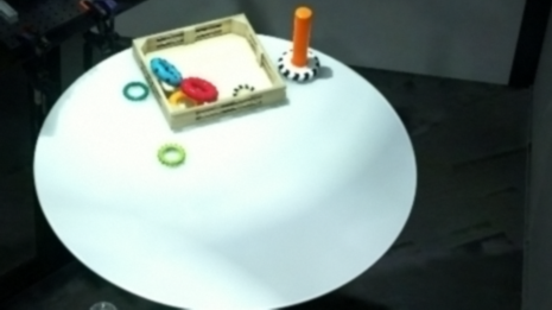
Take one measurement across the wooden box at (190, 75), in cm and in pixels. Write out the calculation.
Physical size ≈ 31.0 cm
Edge pixels: (148, 86), (268, 55)
Size in pixels = √((268 − 148)² + (86 − 55)²) = 124 px
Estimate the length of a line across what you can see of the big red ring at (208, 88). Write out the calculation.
Physical size ≈ 9.4 cm
Edge pixels: (180, 83), (217, 96)
Size in pixels = √((217 − 180)² + (96 − 83)²) = 39 px
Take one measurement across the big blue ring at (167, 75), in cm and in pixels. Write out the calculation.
Physical size ≈ 9.4 cm
Edge pixels: (153, 59), (180, 86)
Size in pixels = √((180 − 153)² + (86 − 59)²) = 38 px
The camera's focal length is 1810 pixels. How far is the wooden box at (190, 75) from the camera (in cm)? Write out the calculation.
Distance = focal length × physical size ÷ size in pixels = 1810 × 31.0 ÷ 124 = 452.5 cm
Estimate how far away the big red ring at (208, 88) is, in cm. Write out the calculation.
Distance = focal length × physical size ÷ size in pixels = 1810 × 9.4 ÷ 39 = 436.3 cm
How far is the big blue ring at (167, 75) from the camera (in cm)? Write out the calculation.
Distance = focal length × physical size ÷ size in pixels = 1810 × 9.4 ÷ 38 = 447.7 cm
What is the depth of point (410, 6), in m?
5.959
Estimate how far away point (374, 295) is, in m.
5.446
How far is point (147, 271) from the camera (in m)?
4.052
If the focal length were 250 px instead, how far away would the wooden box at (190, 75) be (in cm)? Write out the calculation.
Distance = focal length × physical size ÷ size in pixels = 250 × 31.0 ÷ 124 = 62.5 cm
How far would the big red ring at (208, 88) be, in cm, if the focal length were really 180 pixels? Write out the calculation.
Distance = focal length × physical size ÷ size in pixels = 180 × 9.4 ÷ 39 = 43.4 cm
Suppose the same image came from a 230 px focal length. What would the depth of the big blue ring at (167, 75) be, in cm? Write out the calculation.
Distance = focal length × physical size ÷ size in pixels = 230 × 9.4 ÷ 38 = 56.9 cm
